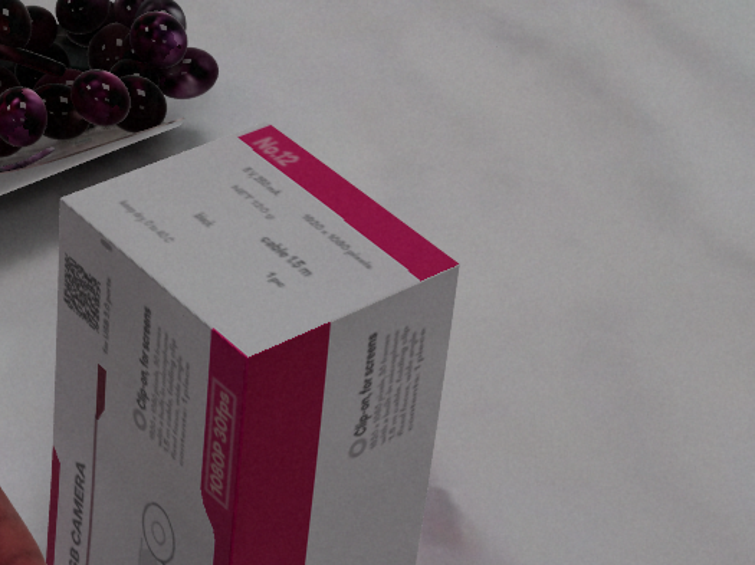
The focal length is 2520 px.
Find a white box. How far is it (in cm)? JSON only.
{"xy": [294, 393], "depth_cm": 59.4}
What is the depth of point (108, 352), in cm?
62.9
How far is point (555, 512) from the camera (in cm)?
72.9
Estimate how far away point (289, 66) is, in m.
0.92
